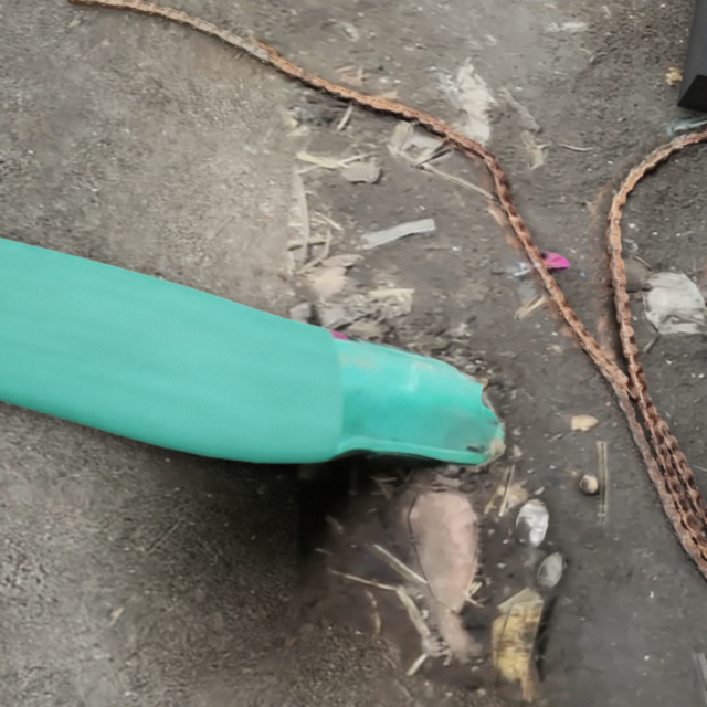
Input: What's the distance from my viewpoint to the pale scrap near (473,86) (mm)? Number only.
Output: 668
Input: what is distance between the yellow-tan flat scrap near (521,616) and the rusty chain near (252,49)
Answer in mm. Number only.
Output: 476
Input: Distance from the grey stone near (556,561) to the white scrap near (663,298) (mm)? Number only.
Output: 206
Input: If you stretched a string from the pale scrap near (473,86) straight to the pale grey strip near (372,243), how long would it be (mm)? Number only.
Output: 147
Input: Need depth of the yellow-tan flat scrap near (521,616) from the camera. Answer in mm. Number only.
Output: 581
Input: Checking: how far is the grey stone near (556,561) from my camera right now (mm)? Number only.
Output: 585
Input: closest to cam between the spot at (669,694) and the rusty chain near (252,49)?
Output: spot at (669,694)
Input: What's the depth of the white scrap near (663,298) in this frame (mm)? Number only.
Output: 627
